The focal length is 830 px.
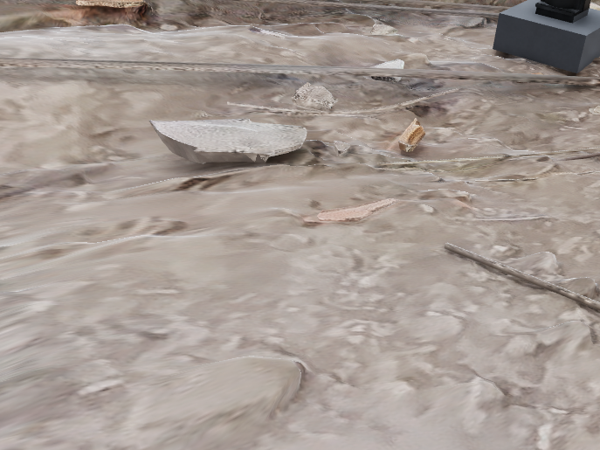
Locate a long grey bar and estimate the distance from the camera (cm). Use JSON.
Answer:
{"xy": [95, 65], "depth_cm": 115.4}

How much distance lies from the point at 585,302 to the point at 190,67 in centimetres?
64.7

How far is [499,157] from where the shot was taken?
40.09 inches

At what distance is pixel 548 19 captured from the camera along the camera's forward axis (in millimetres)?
1271

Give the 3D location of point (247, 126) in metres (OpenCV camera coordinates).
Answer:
(-0.065, -0.123, 1.034)

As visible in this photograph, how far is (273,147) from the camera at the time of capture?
3.252 ft

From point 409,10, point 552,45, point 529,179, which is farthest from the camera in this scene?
point 409,10

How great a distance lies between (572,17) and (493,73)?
0.622 ft

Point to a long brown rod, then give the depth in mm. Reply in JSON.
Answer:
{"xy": [560, 291], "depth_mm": 762}

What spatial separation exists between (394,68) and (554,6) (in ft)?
0.965

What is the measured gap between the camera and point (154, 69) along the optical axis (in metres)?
1.161

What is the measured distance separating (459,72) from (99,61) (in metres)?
0.504

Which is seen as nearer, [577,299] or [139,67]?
[577,299]

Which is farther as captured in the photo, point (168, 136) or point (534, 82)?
point (534, 82)

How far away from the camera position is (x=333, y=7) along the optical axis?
1435mm

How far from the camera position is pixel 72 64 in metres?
1.152

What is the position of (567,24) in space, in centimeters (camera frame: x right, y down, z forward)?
(40.2, -30.2, 125.8)

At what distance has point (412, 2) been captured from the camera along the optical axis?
4.840 feet

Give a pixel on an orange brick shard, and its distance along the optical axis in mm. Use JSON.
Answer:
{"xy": [410, 134], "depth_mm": 1068}

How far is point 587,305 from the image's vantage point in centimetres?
75.0

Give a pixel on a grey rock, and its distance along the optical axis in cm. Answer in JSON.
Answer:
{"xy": [212, 146], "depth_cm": 99.9}
